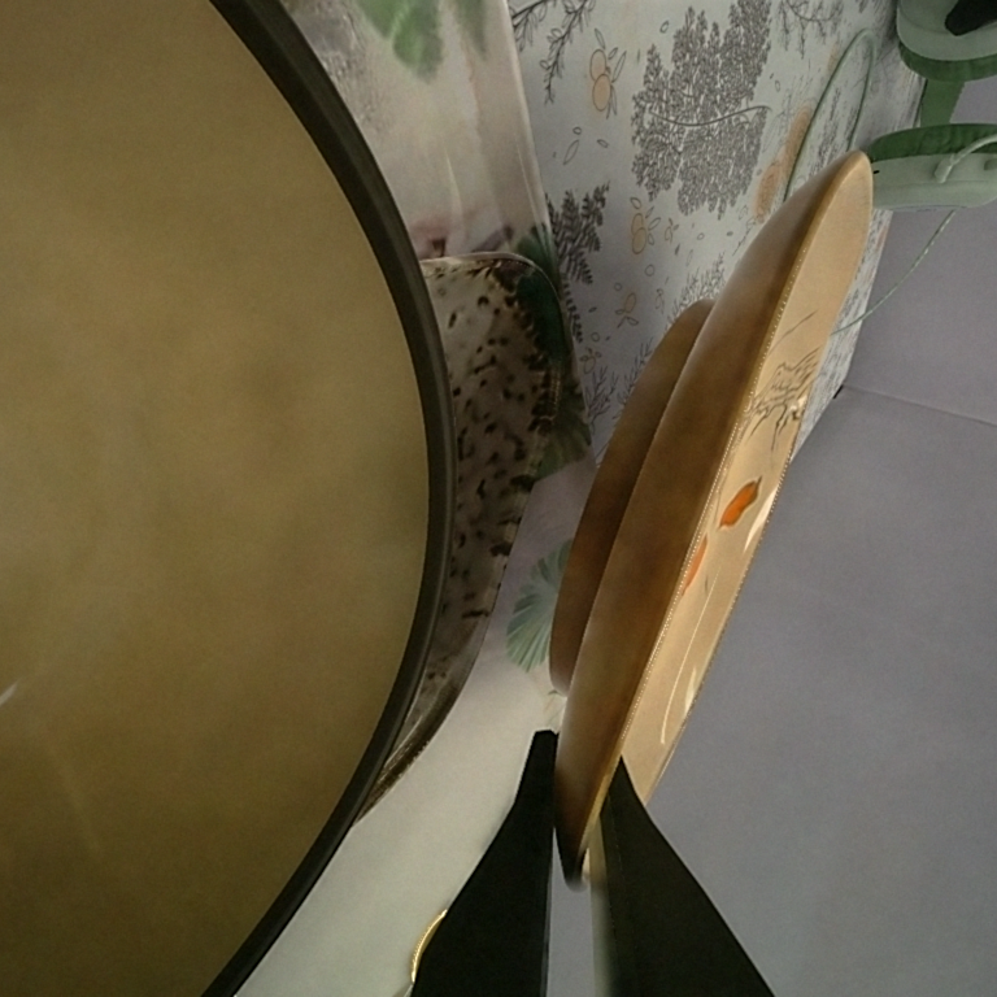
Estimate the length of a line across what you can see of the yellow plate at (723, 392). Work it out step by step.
True span ≈ 13.0 cm
Opposite edges: (554, 819), (811, 176)
Span in the image = √((811 − 554)² + (819 − 176)²) = 692 px
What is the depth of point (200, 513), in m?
0.09
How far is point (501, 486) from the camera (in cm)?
19.6
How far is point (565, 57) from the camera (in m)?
0.17
